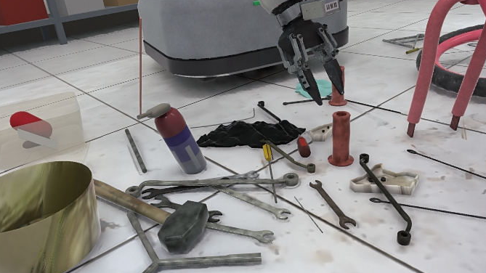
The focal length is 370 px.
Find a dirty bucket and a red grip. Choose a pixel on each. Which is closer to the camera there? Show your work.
Dirty bucket: at (50, 233), depth ≈ 43.3 cm
Red grip: at (338, 137), depth ≈ 60.4 cm
Depths: 43.3 < 60.4
Closer: dirty bucket
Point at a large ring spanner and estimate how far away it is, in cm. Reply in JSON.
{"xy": [292, 181], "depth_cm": 57.9}
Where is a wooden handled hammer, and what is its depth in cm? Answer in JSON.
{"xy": [176, 237], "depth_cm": 46.4}
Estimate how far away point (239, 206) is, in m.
0.55
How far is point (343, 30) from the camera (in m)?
1.10
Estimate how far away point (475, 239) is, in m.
0.44
